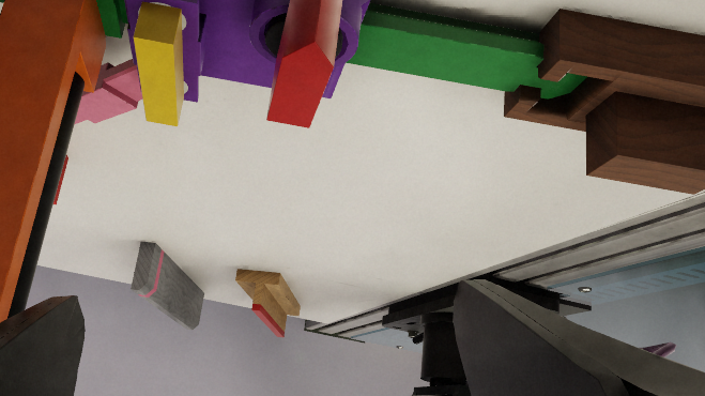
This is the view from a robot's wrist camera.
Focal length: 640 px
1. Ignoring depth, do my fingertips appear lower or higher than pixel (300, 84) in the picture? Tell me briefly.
In the picture, the fingertips appear lower than pixel (300, 84).
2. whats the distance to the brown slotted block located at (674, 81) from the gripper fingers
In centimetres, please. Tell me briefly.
Around 15.9 centimetres to the brown slotted block located at (674, 81).
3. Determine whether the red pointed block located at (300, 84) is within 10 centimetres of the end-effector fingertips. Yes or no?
yes
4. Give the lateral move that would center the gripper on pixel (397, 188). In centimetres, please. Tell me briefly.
Just about 8.2 centimetres right.
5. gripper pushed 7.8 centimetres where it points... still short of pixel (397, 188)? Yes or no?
yes
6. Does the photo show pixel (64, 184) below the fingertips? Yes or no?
No.
